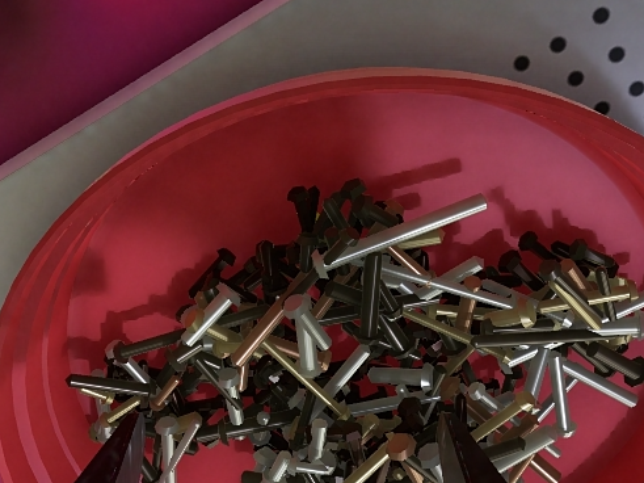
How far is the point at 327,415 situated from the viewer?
17.0 centimetres

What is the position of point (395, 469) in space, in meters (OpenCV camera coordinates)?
(0.014, 0.043, 0.164)

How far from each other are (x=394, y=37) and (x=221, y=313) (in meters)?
0.057

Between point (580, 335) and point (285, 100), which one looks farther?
point (580, 335)

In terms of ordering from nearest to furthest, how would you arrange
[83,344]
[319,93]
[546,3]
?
[319,93] < [546,3] < [83,344]

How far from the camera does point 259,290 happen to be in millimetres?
166

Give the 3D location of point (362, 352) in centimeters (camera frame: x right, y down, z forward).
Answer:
(0.8, 2.1, 16.2)

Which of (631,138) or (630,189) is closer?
(631,138)

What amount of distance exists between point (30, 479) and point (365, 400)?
65 mm

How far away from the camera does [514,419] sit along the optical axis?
15.6 centimetres

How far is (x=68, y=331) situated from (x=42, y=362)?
0.40 inches

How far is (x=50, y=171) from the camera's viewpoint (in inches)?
6.12

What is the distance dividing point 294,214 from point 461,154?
0.104ft

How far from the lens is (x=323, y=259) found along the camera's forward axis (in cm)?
14.6

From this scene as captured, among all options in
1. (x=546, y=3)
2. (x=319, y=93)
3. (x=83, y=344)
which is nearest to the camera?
(x=319, y=93)

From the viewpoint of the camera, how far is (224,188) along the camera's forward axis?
15.6cm

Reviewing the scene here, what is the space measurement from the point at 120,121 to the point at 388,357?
70 mm

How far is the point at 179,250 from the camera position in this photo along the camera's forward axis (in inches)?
6.35

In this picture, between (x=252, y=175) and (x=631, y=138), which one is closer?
(x=631, y=138)

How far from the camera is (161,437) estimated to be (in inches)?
6.63

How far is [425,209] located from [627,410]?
0.065 metres

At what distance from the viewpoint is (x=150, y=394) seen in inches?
6.51

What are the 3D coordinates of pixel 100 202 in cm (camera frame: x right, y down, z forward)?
(-3.5, -0.6, 13.5)
